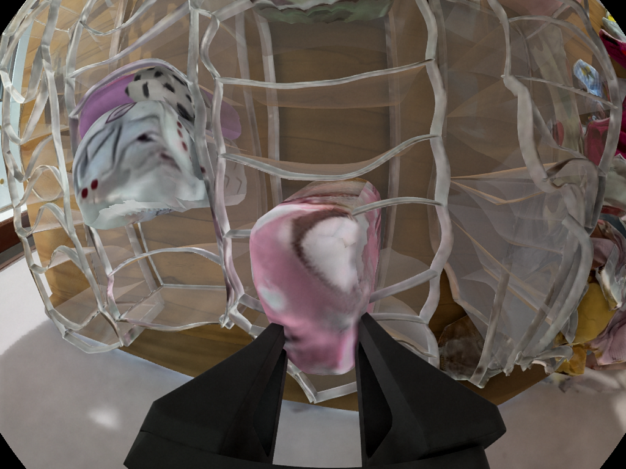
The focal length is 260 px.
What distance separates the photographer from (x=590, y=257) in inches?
3.18

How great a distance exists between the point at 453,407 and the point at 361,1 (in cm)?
14.7

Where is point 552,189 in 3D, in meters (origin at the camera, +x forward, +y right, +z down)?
(0.084, 0.117, -0.022)

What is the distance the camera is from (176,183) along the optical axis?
0.282 feet

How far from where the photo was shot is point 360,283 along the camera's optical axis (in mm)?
91

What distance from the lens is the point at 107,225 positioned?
0.101m

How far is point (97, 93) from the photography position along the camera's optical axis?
81mm

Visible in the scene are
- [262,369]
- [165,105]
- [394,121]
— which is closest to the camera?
[262,369]

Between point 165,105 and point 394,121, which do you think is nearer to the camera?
point 165,105

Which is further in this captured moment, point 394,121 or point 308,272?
point 394,121

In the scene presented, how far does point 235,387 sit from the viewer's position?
0.166ft

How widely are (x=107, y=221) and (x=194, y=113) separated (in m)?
0.069

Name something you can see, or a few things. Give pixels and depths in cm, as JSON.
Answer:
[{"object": "white printed garment", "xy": [152, 149], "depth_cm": 7.6}, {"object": "rolled pink garment", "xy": [290, 262], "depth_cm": 7.9}]

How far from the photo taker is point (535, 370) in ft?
0.546

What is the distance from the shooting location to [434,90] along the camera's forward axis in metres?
0.082

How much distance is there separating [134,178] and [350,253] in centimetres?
8.7

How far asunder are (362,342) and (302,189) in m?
0.072

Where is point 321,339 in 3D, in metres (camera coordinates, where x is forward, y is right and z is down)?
(0.092, 0.003, 0.040)
